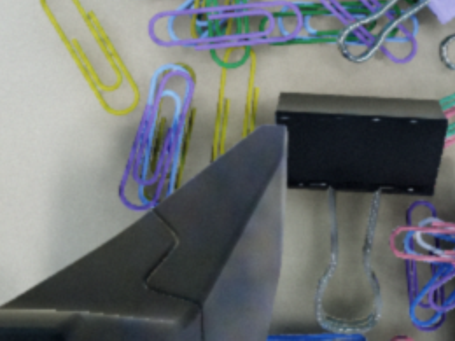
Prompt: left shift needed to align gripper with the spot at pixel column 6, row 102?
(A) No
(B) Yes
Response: (B) Yes

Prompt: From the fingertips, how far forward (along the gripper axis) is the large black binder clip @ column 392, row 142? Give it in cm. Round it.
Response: 2 centimeters

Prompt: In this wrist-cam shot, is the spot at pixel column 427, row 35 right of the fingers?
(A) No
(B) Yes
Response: (B) Yes

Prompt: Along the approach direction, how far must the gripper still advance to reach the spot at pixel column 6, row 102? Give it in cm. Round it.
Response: 3 centimeters

